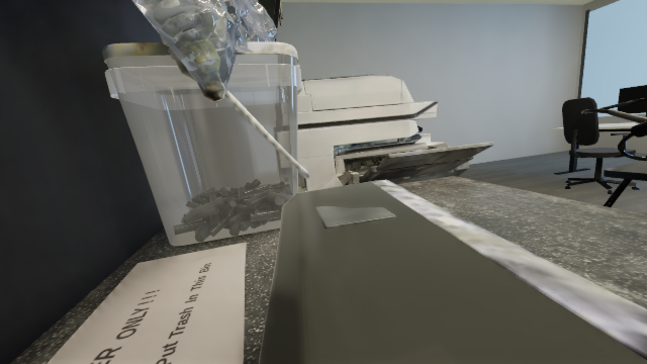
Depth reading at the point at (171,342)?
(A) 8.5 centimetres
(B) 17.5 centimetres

(B) 17.5 centimetres

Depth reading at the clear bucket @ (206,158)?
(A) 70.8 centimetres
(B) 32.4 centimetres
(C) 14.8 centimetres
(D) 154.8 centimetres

(B) 32.4 centimetres

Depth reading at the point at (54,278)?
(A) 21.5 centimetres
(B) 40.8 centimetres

(A) 21.5 centimetres

